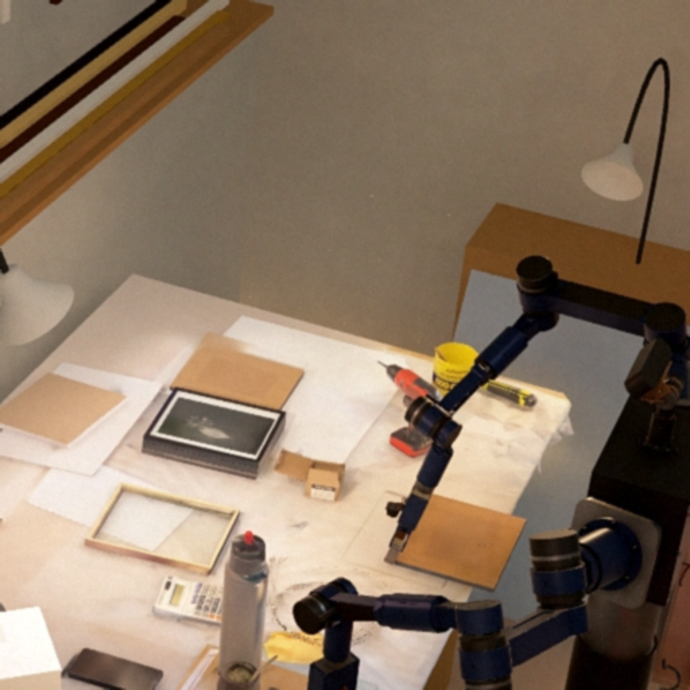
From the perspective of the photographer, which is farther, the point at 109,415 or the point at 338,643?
the point at 109,415

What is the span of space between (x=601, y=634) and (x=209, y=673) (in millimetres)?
752

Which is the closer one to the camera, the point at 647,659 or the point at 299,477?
the point at 647,659

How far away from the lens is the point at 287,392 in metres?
4.623

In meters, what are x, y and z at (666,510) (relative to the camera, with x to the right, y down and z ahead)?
(0.570, 0.293, 3.550)

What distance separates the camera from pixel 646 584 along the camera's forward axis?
11.486 ft

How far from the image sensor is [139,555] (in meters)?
4.077

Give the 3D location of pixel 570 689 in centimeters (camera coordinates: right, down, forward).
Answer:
(44.4, 67.7, 393.5)

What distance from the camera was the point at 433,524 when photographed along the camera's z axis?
4263 millimetres

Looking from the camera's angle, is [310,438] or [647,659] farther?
[310,438]

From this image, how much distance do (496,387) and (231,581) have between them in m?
1.268

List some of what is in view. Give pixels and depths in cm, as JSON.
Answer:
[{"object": "white mat board", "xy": [113, 427], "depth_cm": 446.5}, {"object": "white calculator", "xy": [193, 604], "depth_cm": 395.5}]

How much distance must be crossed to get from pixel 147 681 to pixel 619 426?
100.1 cm

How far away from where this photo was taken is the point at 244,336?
486.5cm

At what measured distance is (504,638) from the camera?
3110 mm

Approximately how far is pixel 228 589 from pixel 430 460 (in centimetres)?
56.7

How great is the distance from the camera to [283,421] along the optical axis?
4.503m

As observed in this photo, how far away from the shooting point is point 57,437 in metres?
4.392
